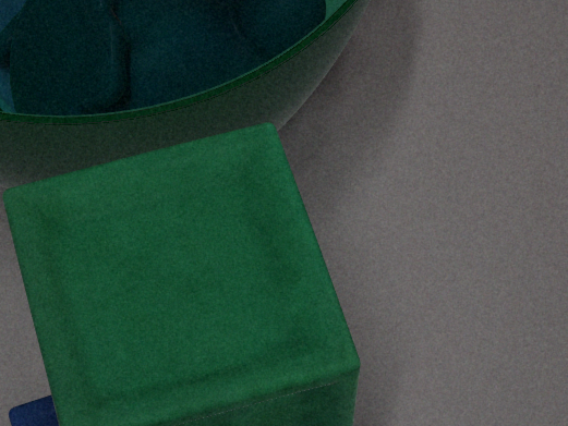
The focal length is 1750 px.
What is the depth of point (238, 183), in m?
0.328
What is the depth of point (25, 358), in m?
0.429
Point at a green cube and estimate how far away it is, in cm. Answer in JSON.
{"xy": [219, 297], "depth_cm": 31.6}
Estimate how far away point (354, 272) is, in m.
0.435
